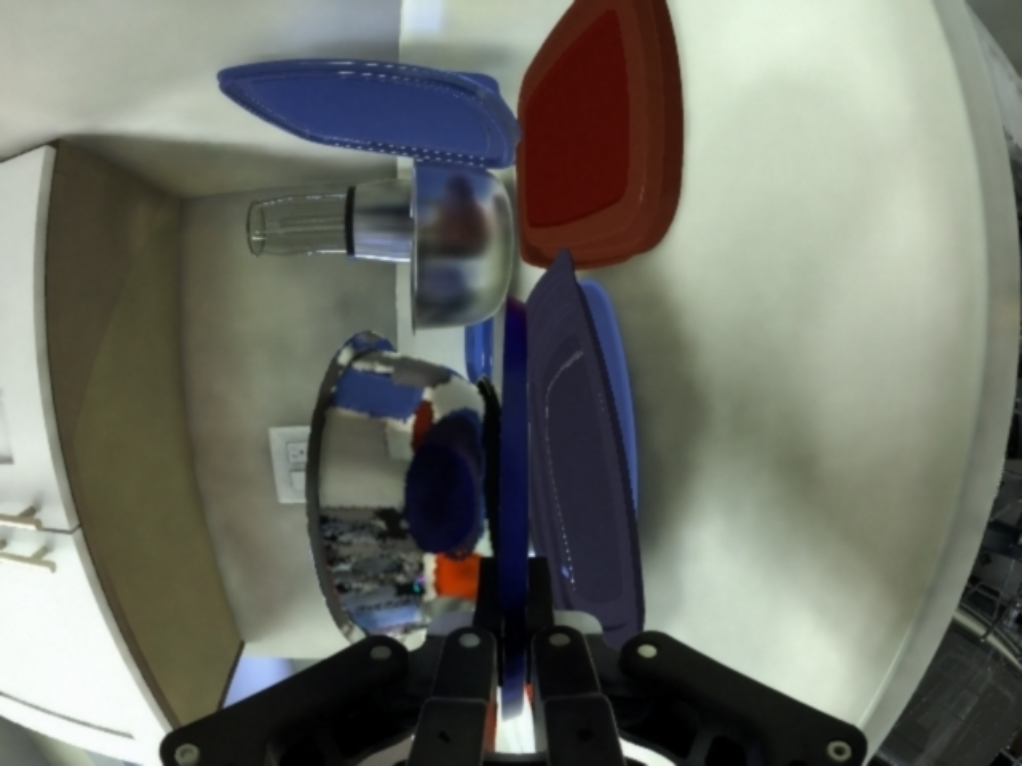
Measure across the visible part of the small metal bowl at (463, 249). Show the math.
Physical size ≈ 15.2 cm
Edges: (462, 164), (462, 327)
Size in the image = 327 - 164 = 163 px
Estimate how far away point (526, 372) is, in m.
0.13
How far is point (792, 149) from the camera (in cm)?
10.1
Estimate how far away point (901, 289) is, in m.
0.07
